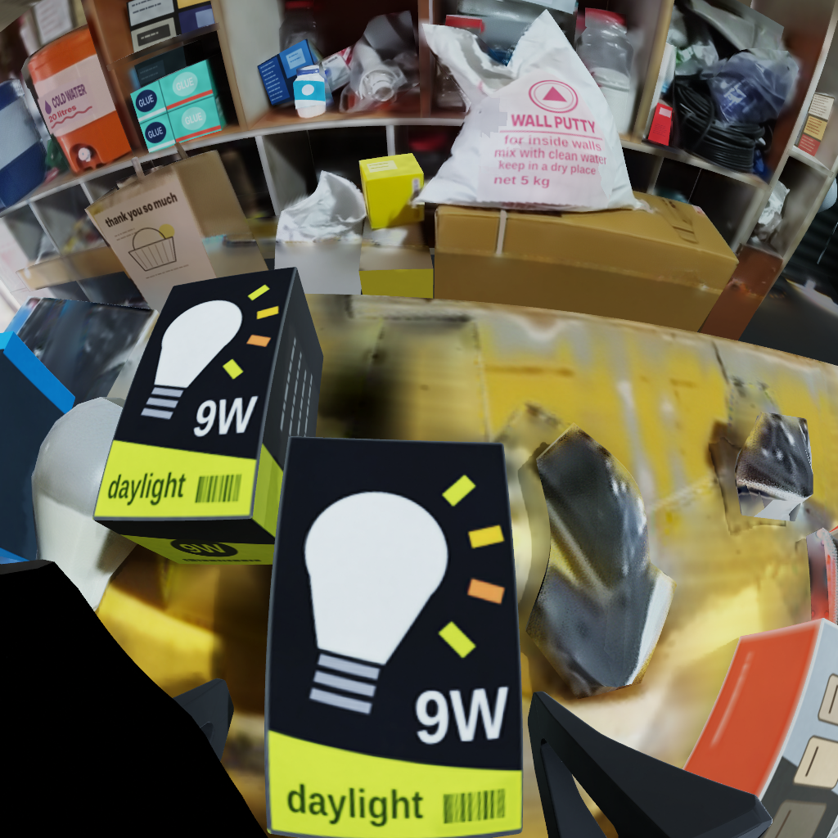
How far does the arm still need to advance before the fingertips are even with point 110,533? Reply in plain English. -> Roughly 2.5 centimeters.
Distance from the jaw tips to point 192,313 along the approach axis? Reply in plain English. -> 5.7 centimeters more.
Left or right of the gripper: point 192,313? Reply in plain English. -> Point 192,313? left.
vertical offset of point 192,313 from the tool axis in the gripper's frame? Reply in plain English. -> It's 12.0 centimeters up in the gripper's frame.
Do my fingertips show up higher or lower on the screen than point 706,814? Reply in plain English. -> The fingertips are higher in the image.
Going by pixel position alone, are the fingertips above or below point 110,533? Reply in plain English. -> The fingertips appear below point 110,533 in the picture.
